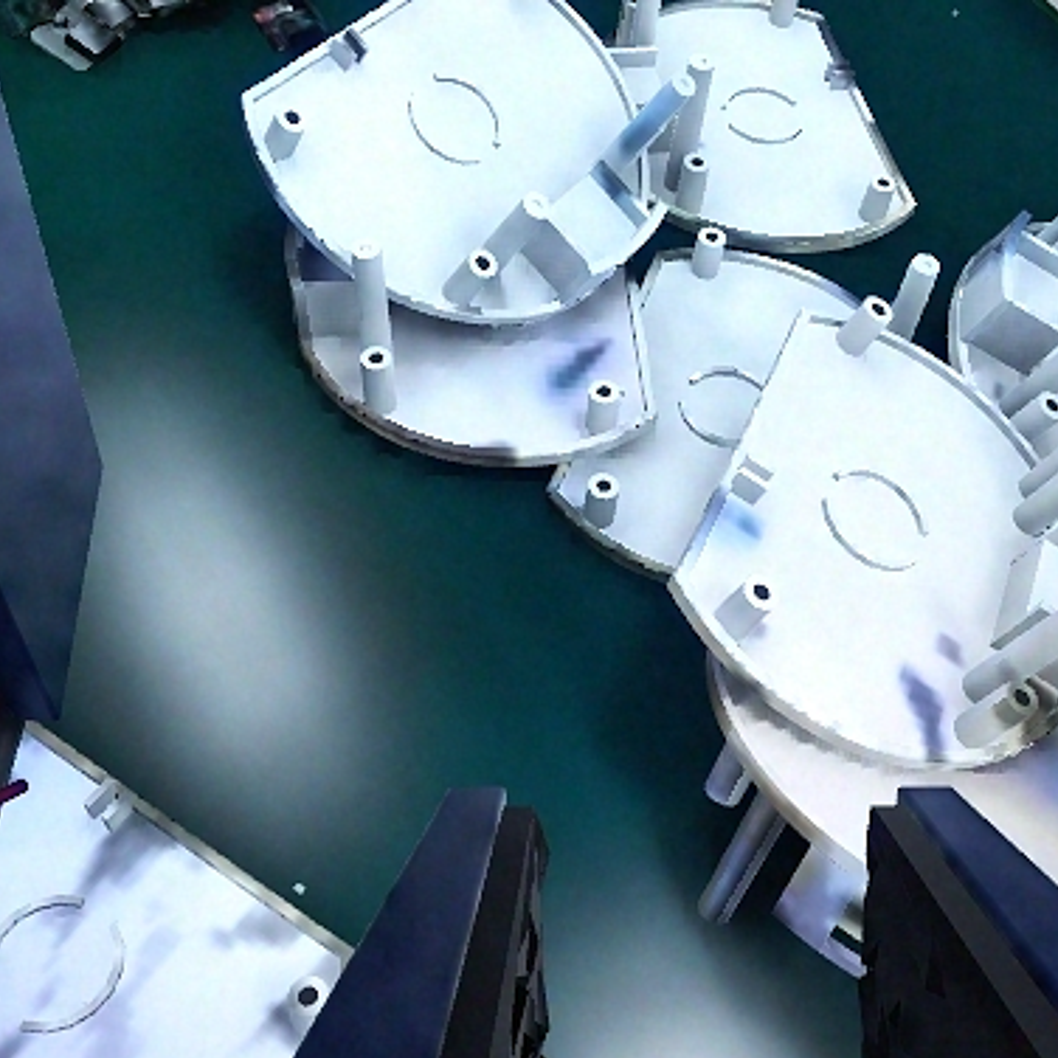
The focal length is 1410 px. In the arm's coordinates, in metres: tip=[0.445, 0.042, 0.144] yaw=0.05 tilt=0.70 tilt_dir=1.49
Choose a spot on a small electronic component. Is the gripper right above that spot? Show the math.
Small electronic component: at (277, 18)
Where the gripper would land: below the picture
Error right in the picture ≈ -0.070 m
Error up in the picture ≈ 0.250 m
Picture right, in the arm's axes = (cos(yaw), sin(yaw)) = (cos(0.05), sin(0.05)) = (0.999, 0.050)
Picture up, in the arm's axes = (-sin(yaw), cos(yaw)) = (-0.050, 0.999)
Move = error right × picture right + error up × picture up = -0.070 × (0.999, 0.050) + 0.250 × (-0.050, 0.999) = (-0.082, 0.246) m
Goal = tip + move = (0.445, 0.042) + (-0.082, 0.246) = (0.363, 0.288) m
Distance to move = √((-0.082)² + 0.246²) = 0.259 m
Lined up (within 0.02 m)? 0.259 ≥ 0.02, so no
